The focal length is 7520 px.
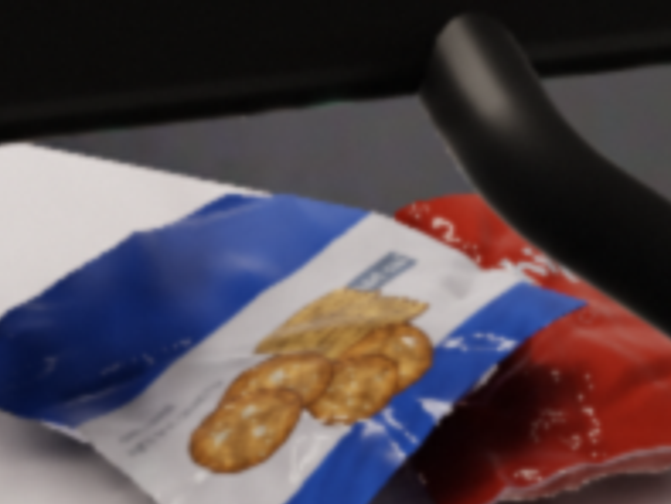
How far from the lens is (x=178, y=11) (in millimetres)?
1150

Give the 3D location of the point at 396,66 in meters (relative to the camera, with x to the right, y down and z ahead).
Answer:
(0.009, -0.029, 1.165)

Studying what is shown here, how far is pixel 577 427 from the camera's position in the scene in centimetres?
230.1

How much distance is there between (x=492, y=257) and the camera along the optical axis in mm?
2368

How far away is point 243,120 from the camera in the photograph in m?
3.808

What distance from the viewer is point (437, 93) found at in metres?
1.165

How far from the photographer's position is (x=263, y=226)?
240.4cm

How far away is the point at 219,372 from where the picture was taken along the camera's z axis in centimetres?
233.5

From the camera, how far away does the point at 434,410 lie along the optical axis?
227.2 centimetres

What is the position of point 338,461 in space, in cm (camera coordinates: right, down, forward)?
(0.1, 6.3, 227.5)
